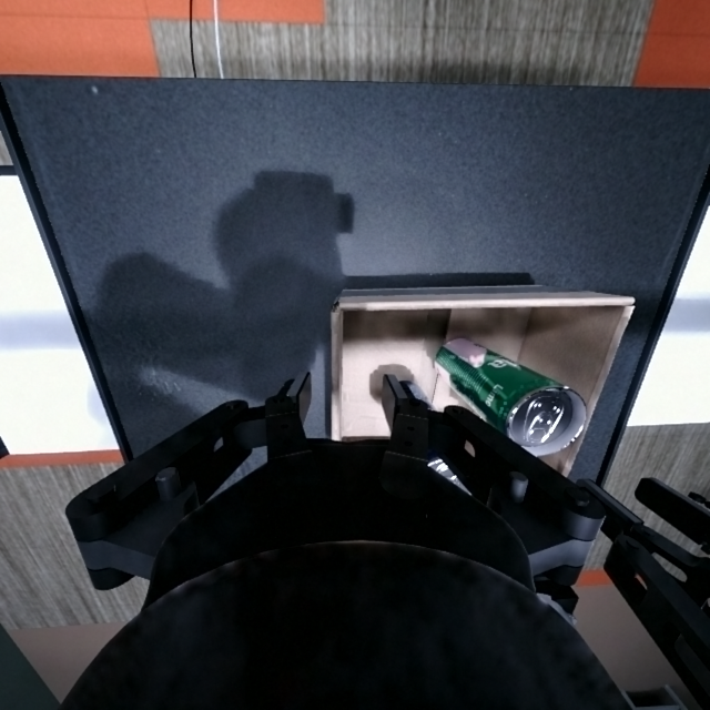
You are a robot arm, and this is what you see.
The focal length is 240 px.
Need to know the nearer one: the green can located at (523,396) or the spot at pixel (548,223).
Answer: Pretty sure it's the green can located at (523,396).
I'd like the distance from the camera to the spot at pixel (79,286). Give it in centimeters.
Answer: I'd estimate 24.1 cm.
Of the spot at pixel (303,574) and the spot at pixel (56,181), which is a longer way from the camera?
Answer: The spot at pixel (56,181), it's more distant.
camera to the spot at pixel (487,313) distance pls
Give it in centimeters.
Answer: The camera is 25.7 cm from the spot at pixel (487,313).
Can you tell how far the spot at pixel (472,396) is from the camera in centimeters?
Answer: That's 19.4 cm.
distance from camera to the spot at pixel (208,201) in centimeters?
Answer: 22.5 cm, roughly.
